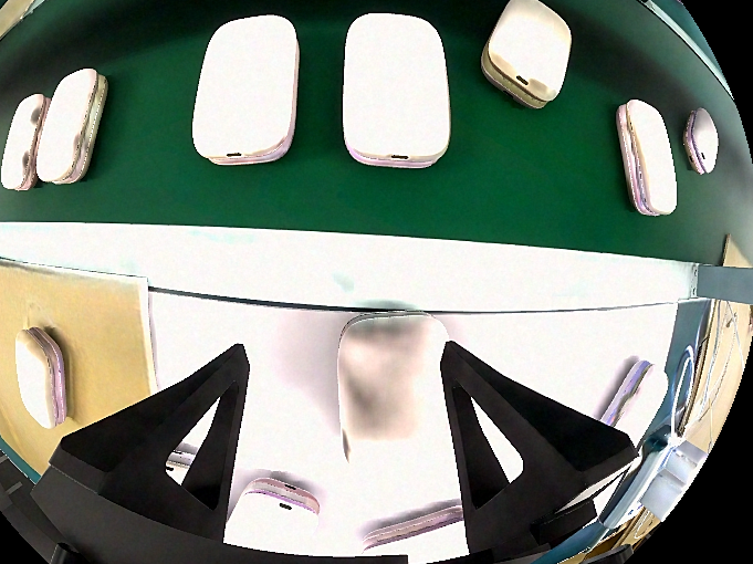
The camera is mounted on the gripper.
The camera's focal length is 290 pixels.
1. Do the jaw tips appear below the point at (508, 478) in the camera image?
no
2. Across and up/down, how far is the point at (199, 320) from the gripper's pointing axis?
left 9.0 cm and down 2.9 cm
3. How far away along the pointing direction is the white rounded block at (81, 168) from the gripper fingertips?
about 8.7 cm
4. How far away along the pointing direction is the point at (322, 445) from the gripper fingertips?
about 1.5 cm
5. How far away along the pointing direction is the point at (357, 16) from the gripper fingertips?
about 14.3 cm
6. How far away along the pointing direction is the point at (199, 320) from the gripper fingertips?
about 5.2 cm
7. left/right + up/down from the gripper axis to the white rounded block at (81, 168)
left 20.0 cm and up 7.1 cm
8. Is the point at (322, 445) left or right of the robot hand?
left
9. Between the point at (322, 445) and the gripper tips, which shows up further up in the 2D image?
the gripper tips
